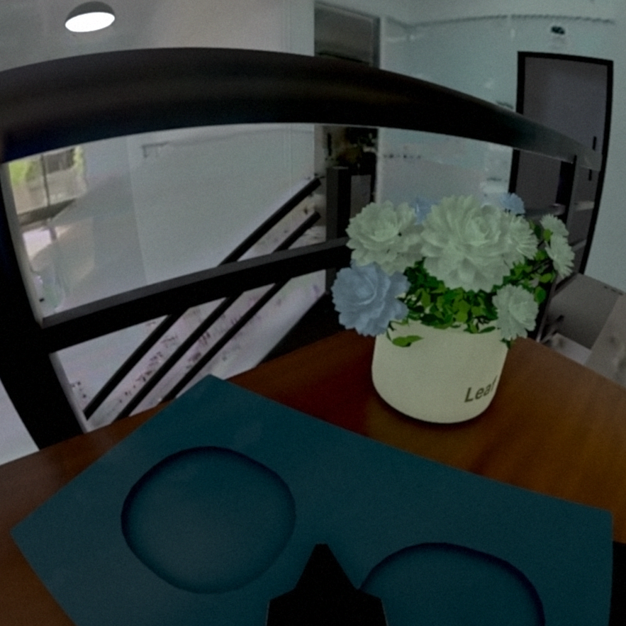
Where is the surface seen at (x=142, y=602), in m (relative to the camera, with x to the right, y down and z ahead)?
(-0.061, 0.103, 0.092)

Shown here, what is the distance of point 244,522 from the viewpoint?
0.430 feet

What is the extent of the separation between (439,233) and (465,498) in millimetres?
131

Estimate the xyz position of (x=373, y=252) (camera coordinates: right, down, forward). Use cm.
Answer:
(3.4, -3.4, 20.2)

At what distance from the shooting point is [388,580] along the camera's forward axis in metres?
0.107

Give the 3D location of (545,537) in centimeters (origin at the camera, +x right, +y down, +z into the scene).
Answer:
(9.8, 9.3, 11.1)

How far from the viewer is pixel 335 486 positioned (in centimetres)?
14.5

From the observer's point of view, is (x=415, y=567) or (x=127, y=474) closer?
(x=415, y=567)

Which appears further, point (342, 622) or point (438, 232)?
point (438, 232)

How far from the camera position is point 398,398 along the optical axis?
0.261 m

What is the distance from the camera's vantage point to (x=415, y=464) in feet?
0.508

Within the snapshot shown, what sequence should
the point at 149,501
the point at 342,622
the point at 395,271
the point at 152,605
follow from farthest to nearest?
1. the point at 395,271
2. the point at 149,501
3. the point at 152,605
4. the point at 342,622

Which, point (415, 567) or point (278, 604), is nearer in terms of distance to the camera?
point (278, 604)

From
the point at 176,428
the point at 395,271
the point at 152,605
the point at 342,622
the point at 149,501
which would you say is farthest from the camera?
the point at 395,271

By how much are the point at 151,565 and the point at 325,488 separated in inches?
3.15

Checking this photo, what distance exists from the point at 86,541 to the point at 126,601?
34 millimetres

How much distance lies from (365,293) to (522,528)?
14.5cm

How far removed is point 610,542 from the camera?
0.327 ft

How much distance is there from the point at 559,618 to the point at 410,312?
0.193 m

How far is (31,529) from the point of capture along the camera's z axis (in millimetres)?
107

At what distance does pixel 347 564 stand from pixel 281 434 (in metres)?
0.075

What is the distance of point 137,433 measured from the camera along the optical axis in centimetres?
16.8

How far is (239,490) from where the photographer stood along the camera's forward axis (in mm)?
145
